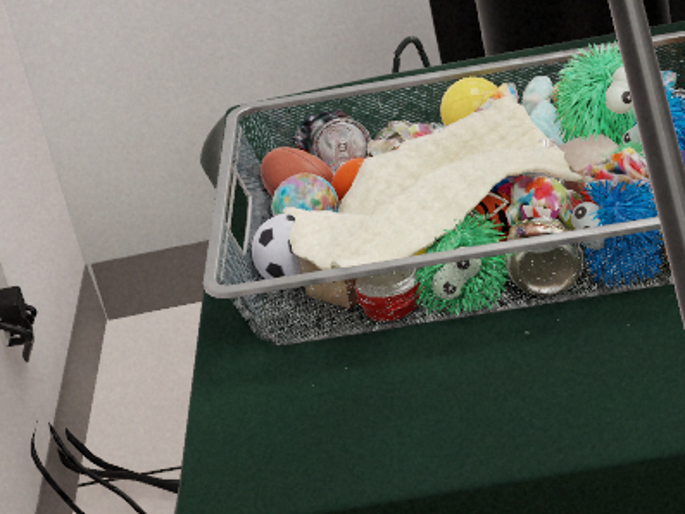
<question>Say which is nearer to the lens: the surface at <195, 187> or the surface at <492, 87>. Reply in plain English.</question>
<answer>The surface at <492, 87> is closer to the camera.</answer>
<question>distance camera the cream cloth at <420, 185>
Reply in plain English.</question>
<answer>About 1.73 m.</answer>
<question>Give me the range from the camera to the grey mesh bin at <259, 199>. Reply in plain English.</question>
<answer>1.94 m.</answer>
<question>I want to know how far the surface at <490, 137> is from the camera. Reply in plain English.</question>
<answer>It's roughly 1.78 m from the lens.</answer>
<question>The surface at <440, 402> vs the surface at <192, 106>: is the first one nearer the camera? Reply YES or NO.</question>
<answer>YES.</answer>
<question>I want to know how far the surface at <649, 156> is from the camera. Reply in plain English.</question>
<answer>0.91 m from the camera.</answer>
